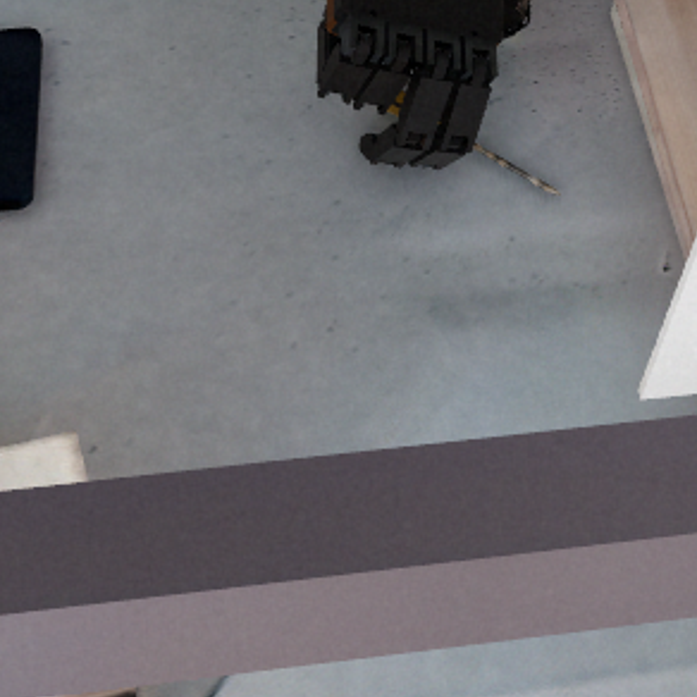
Relative to the camera, point (22,106) sits at a depth of 1.2 m.
Relative to the camera, point (652,3) sits at a depth of 1.2 m.
Relative to the camera, point (416,77) sits at a depth of 1.1 m.
Relative to the camera, point (648,53) sits at a depth of 1.2 m.
Relative to the camera, point (63,469) sits at a depth of 0.9 m.
